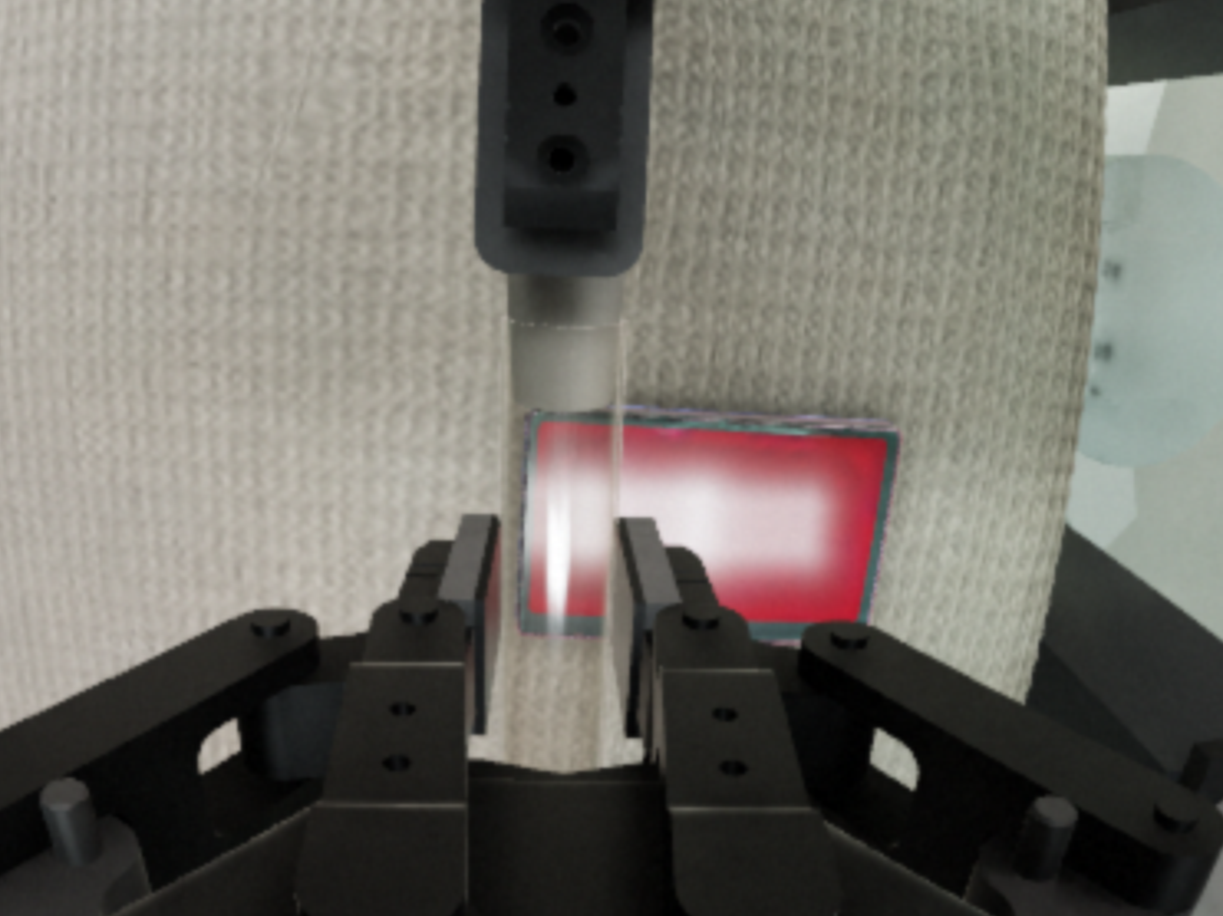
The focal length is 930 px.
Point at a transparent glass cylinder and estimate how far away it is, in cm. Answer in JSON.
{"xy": [542, 367], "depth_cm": 13.8}
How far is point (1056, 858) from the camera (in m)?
0.07
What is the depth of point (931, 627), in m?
0.32
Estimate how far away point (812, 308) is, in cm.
29.3
